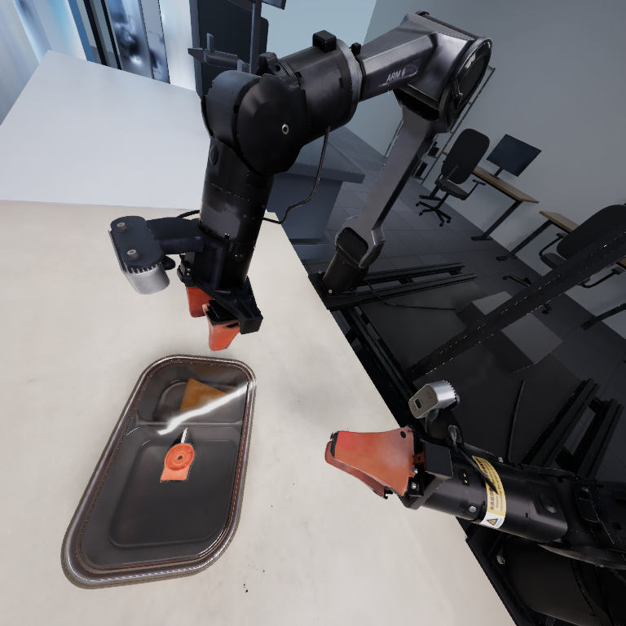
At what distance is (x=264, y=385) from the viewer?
401 mm

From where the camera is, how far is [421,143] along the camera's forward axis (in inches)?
12.77

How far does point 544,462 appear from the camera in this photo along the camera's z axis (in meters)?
0.48

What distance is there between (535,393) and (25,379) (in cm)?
110.9

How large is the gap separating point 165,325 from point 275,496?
345mm

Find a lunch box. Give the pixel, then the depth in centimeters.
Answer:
(114, 579), 19.3 centimeters

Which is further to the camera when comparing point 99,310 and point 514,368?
point 514,368

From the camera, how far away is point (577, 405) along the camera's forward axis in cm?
63.1

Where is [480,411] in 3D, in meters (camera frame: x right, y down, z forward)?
(0.409, 0.240, 0.534)

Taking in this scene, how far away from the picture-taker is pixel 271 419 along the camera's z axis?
36.9 centimetres

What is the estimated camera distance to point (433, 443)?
0.23 metres

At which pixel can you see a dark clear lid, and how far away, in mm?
[138, 489], 229 mm

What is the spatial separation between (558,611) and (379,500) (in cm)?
22.5

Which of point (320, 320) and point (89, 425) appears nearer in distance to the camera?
point (89, 425)

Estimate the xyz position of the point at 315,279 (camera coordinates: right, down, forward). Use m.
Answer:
(0.008, -0.094, 0.610)

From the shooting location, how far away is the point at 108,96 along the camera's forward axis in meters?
0.96

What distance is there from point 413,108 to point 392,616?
2.204 ft

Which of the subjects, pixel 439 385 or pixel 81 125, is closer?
pixel 439 385

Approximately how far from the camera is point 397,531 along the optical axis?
32.6 cm
